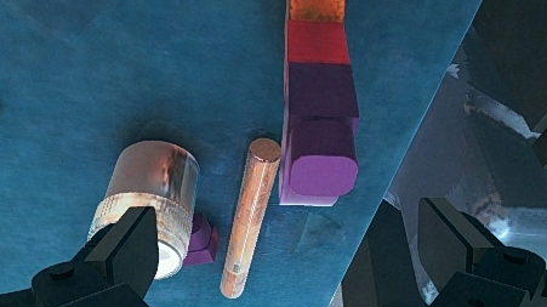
Operator: For alignment with the red block at (305, 35), how much vertical motion in the tool frame does the gripper need (centimeters)? Number only. Count down as positive.
Robot: -6.0
Operator: Which way and how far, horizontally and vertically, to line the fingers up with the purple block at (315, 148) (centimeters)? Number only. Use signs: + is right and down.
Robot: [1.2, -1.5]
Operator: Say how far the tool tip is from point (198, 13). (Unit: centimeters) Number only.
Robot: 18.6
Operator: How far are the tips of the gripper jaws from the jar at (167, 165) (centimeters)? Number only.
Robot: 22.9
Operator: how much to nudge the hand left or right for the brown wooden rod at (254, 208)
(Unit: centimeters) Number only. Use signs: + is right.
Robot: -2.5
Operator: For alignment with the red block at (305, 35), what lateral step should the arm take (centimeters)? Number only. Count right as positive.
Robot: 1.1
